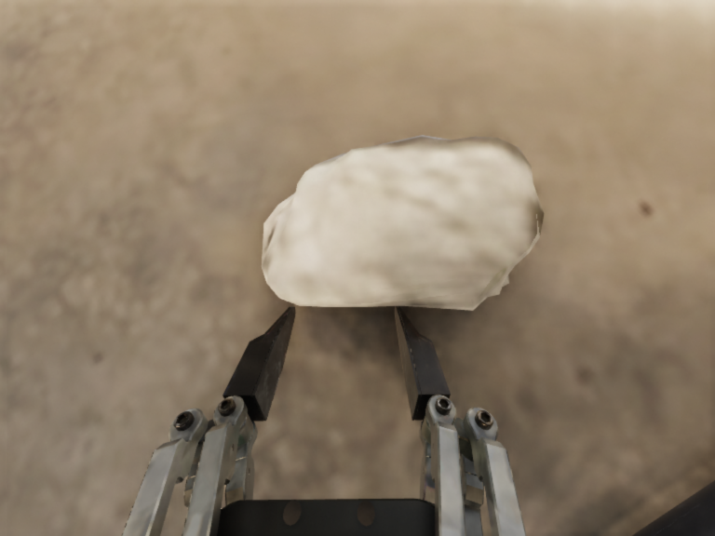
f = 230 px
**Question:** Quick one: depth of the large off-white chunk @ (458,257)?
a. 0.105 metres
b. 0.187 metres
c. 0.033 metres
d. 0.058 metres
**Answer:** a

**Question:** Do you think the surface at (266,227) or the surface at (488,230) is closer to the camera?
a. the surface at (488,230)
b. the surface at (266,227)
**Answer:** a

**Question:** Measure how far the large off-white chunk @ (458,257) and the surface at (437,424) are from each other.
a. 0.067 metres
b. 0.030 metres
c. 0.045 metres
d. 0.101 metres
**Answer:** a

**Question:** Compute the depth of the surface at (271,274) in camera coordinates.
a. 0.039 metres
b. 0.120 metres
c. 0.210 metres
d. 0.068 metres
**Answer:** b

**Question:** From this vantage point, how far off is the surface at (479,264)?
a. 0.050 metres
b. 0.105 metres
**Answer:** b

